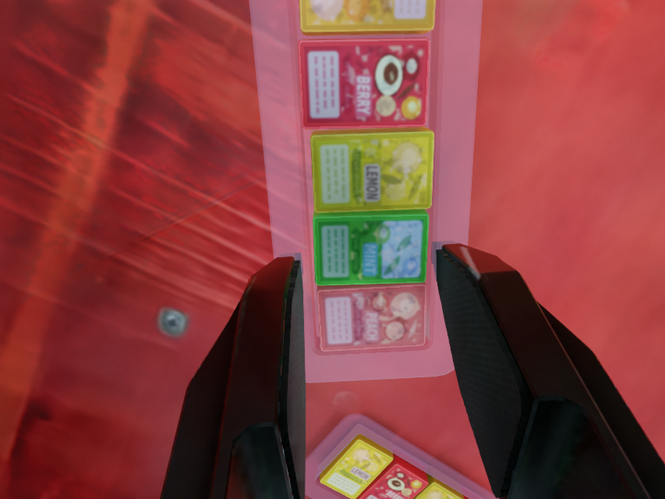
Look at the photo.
### Range to point <545, 497> (m)? Reply in plain English.
The image puts point <545, 497> at a depth of 0.068 m.

### Range to point <408, 9> (m)? Reply in plain English.
The image puts point <408, 9> at a depth of 0.086 m.

### Range to point <386, 458> (m)? Reply in plain English.
The image puts point <386, 458> at a depth of 0.171 m.

### Range to point <326, 110> (m)? Reply in plain English.
The image puts point <326, 110> at a depth of 0.092 m.

### Range to point <261, 395> (m)? Reply in plain English.
The image puts point <261, 395> at a depth of 0.061 m.

### Range to point <472, 381> (m)? Reply in plain English.
The image puts point <472, 381> at a depth of 0.082 m.

### Let me know the depth of point <296, 405>. Give it in m. Reply in plain English.
From the viewpoint of this photo, point <296, 405> is 0.074 m away.

### how far apart point <326, 110> and point <472, 381>
Give it in m. Reply in plain English.
The direct distance between point <326, 110> and point <472, 381> works out to 0.058 m.

